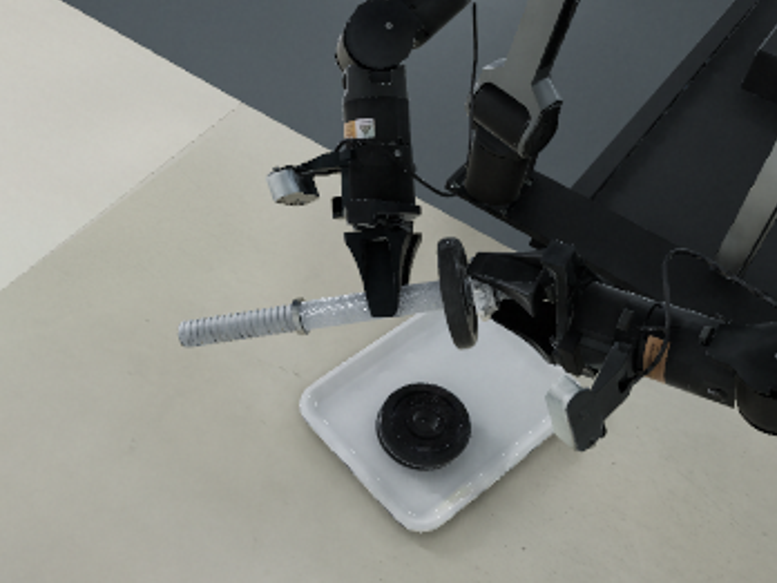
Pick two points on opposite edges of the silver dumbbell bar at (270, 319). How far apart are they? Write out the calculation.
Actual size: about 17.4 cm
Edge pixels: (179, 330), (368, 308)
Size in pixels = sqrt((368 - 179)^2 + (330 - 308)^2) = 190 px
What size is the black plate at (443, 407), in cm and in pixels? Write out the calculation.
Actual size: about 9.5 cm
Edge pixels: (377, 424), (470, 424)
Size in pixels = 470 - 377 = 93 px
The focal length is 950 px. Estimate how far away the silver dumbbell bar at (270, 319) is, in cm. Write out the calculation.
Depth = focal length * actual size / size in pixels = 950 * 17.4 / 190 = 87.0 cm
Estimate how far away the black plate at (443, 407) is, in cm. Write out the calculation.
Depth = focal length * actual size / size in pixels = 950 * 9.5 / 93 = 97.0 cm
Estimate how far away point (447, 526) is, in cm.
92.4
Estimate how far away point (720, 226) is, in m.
1.216
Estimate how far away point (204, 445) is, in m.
0.965
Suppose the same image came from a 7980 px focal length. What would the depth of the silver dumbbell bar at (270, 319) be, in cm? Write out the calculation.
Depth = focal length * actual size / size in pixels = 7980 * 17.4 / 190 = 730.8 cm
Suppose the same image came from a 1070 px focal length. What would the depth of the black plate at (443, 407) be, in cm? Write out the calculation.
Depth = focal length * actual size / size in pixels = 1070 * 9.5 / 93 = 109.3 cm
